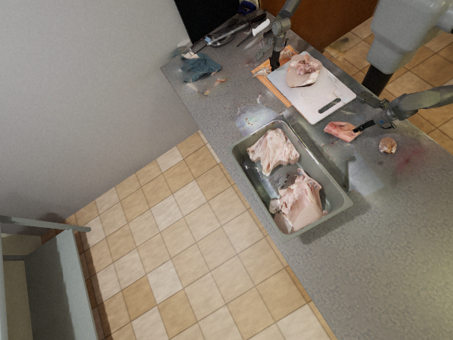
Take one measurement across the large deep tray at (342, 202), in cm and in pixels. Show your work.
True size ≈ 52.9 cm
Edge pixels: (260, 127), (318, 224)
Apparent size = √((318 - 260)² + (224 - 127)²) = 113 px
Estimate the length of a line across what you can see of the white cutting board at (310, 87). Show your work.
True size ≈ 30.0 cm
Edge pixels: (292, 105), (328, 70)
Apparent size = √((328 - 292)² + (105 - 70)²) = 50 px
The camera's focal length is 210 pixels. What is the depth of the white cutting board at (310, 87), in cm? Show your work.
Depth = focal length · true size / apparent size = 210 · 30.0 / 50 = 126.0 cm
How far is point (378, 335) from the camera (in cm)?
80.4
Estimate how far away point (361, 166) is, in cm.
101.3
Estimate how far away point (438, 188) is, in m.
0.906
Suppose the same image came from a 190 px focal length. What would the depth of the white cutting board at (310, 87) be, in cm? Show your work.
Depth = focal length · true size / apparent size = 190 · 30.0 / 50 = 114.0 cm
